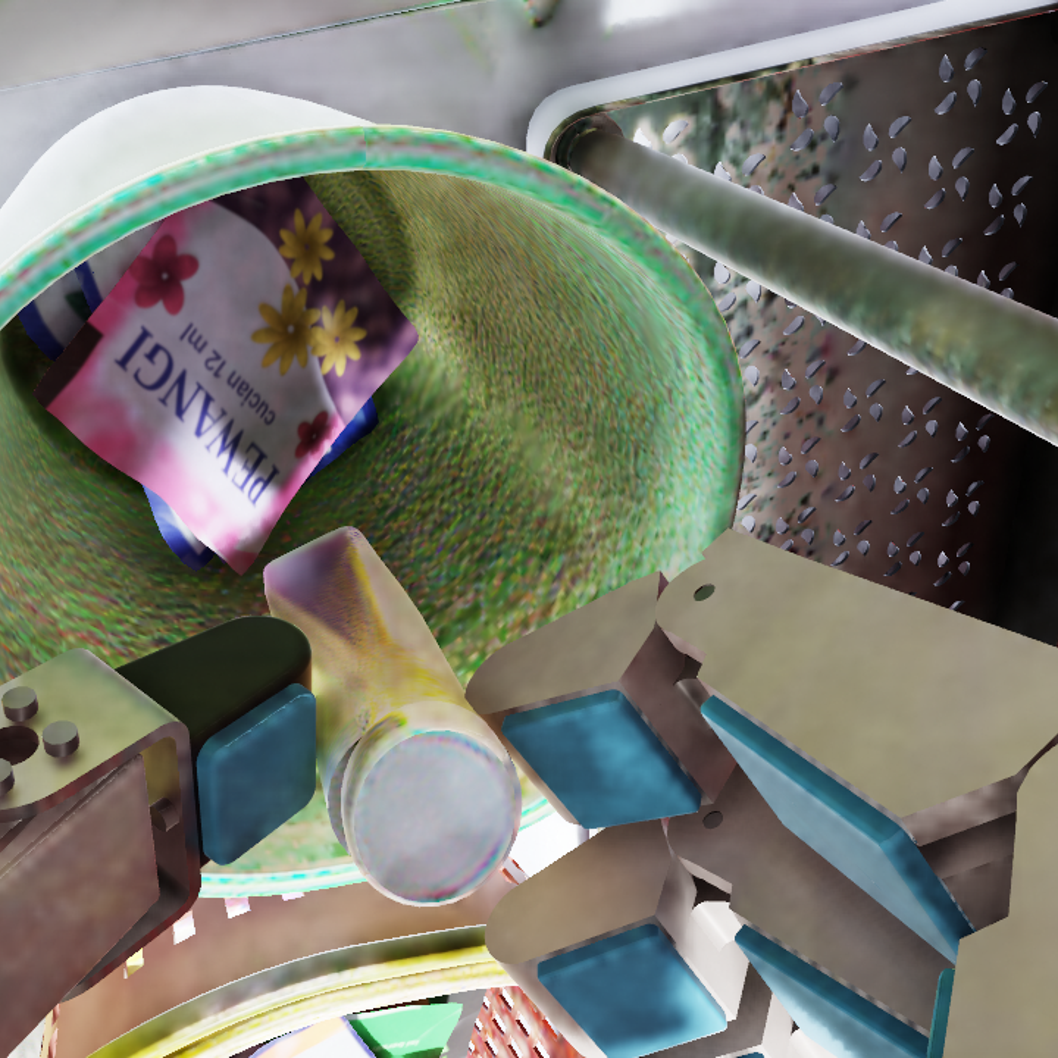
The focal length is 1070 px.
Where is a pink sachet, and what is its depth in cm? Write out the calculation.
Pixel: (207, 401)
Endpoints: (138, 481), (337, 225)
Size in the image = √((337 - 138)² + (481 - 225)²) = 324 px
Actual size ≈ 8.2 cm
Depth = focal length × actual size / size in the image = 1070 × 8.2 / 324 = 27.1 cm
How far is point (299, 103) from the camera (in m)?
0.21
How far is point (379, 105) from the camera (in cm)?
27.6
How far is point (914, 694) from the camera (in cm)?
10.1
